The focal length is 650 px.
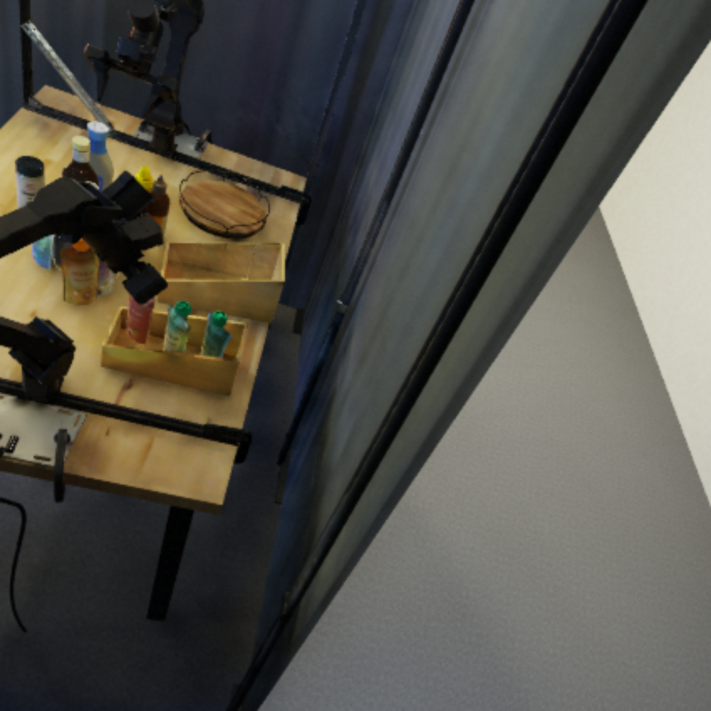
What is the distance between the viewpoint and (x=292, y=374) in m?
2.628

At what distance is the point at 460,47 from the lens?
134.6 cm

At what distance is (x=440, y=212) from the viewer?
43.37 inches

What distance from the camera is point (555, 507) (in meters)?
2.565

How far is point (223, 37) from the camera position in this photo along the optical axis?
218.7 centimetres

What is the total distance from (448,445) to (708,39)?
2.271 metres

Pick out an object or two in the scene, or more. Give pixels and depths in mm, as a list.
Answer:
- round wooden tray [223, 208]: 1828 mm

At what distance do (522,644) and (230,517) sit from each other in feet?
3.505

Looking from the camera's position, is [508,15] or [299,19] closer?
[508,15]

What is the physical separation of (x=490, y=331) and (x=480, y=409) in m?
2.195

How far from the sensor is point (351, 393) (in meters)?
1.463

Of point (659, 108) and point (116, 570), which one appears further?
point (116, 570)

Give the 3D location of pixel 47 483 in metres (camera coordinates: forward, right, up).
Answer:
(2.024, -0.908, -0.388)

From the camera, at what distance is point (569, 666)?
208.5 centimetres

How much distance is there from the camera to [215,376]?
1.381 metres

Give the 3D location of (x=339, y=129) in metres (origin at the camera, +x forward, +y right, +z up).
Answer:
(2.327, -0.046, 0.783)

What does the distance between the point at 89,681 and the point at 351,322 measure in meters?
1.141

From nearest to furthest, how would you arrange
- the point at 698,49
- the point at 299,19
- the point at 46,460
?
the point at 698,49
the point at 46,460
the point at 299,19
